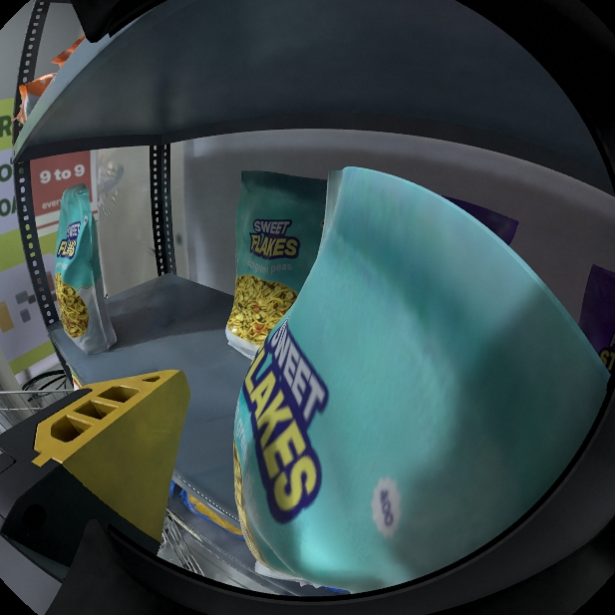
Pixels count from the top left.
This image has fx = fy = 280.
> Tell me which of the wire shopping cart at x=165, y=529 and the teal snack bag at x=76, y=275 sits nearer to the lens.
The teal snack bag
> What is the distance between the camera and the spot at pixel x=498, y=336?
31 mm
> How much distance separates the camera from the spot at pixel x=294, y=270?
389 mm
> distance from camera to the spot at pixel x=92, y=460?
45 mm
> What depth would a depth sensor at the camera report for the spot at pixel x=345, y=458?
74 mm
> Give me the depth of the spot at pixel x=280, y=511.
88 mm
